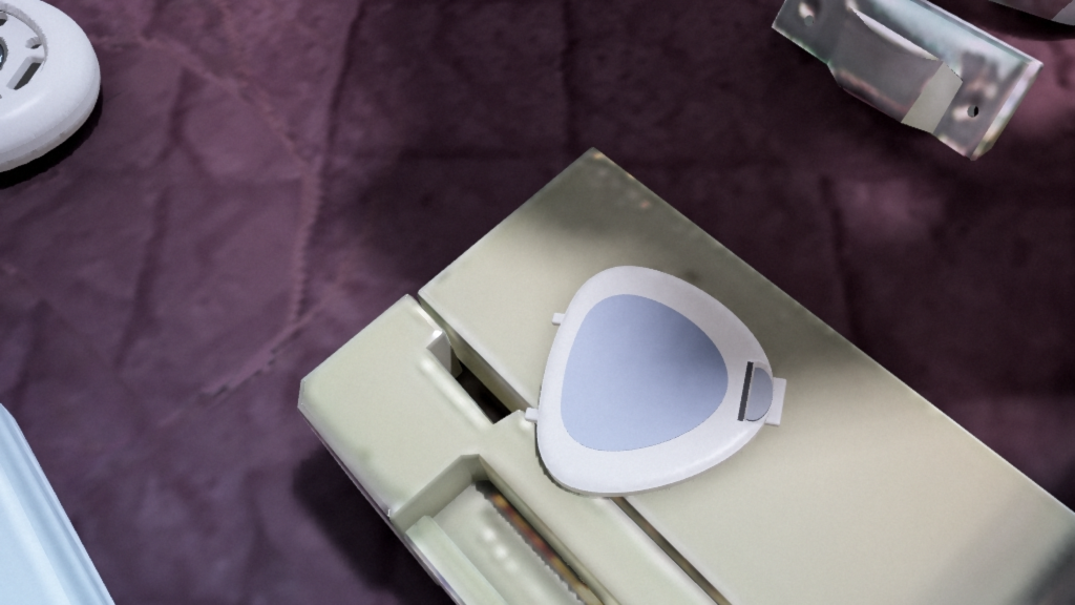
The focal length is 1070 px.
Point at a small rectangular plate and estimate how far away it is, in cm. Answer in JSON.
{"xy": [924, 78], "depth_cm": 21.0}
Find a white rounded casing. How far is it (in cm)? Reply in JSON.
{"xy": [623, 420], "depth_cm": 14.6}
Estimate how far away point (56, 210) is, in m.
0.23
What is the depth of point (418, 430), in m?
0.15
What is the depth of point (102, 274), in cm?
21.9
